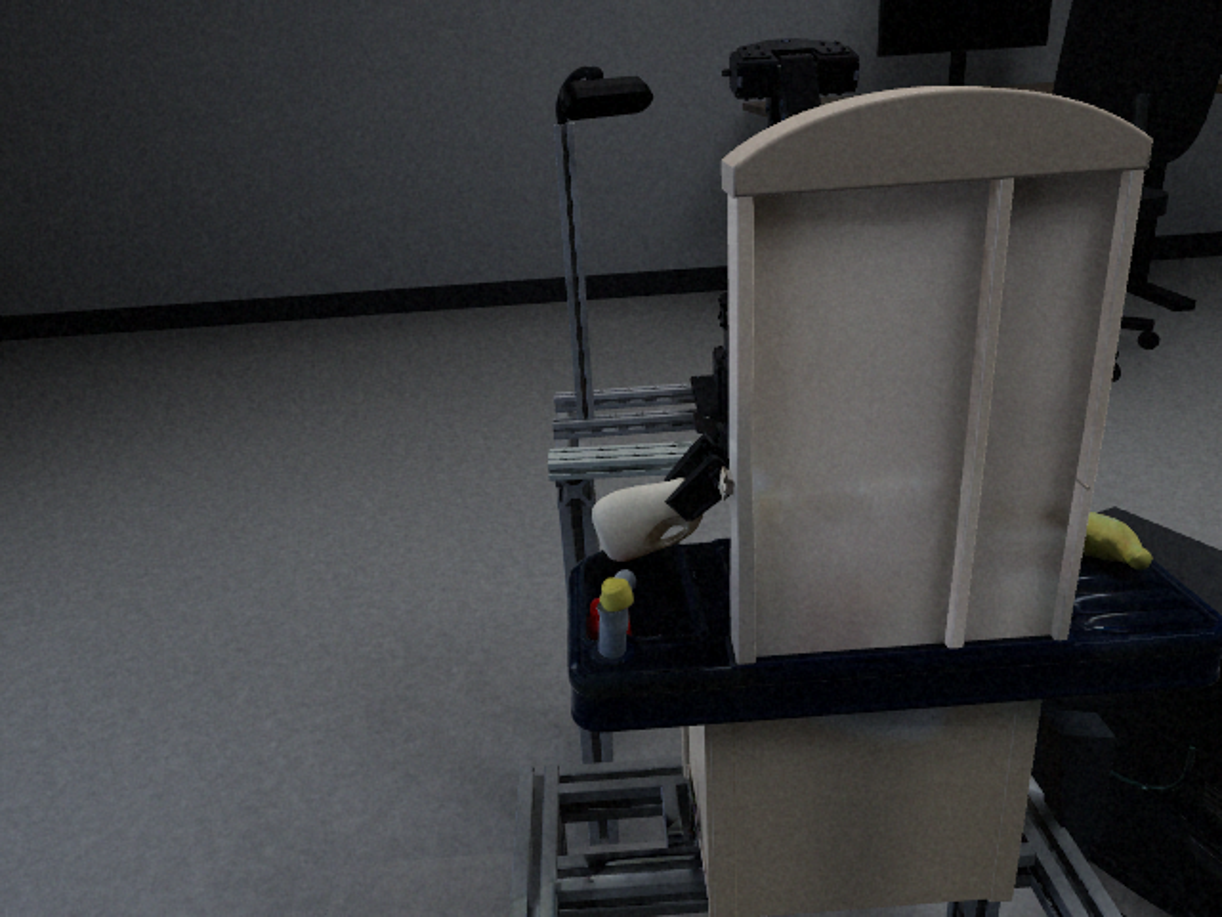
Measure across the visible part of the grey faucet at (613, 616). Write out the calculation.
Actual span ≈ 6.4 cm
Edges: (607, 656), (620, 571)
Span in pixels = √((620 − 607)² + (656 − 571)²) = 86 px
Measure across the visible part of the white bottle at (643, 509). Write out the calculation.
Actual span ≈ 5.5 cm
Edges: (635, 487), (659, 549)
Span in pixels = √((659 − 635)² + (549 − 487)²) = 66 px
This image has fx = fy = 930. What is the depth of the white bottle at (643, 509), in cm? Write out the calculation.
Distance = focal length × actual span ÷ span in pixels = 930 × 5.5 ÷ 66 = 77.5 cm
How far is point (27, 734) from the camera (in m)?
1.46
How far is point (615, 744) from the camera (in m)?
1.36
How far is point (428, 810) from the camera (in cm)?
126.0
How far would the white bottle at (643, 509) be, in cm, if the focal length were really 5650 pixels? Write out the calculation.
Distance = focal length × actual span ÷ span in pixels = 5650 × 5.5 ÷ 66 = 470.8 cm
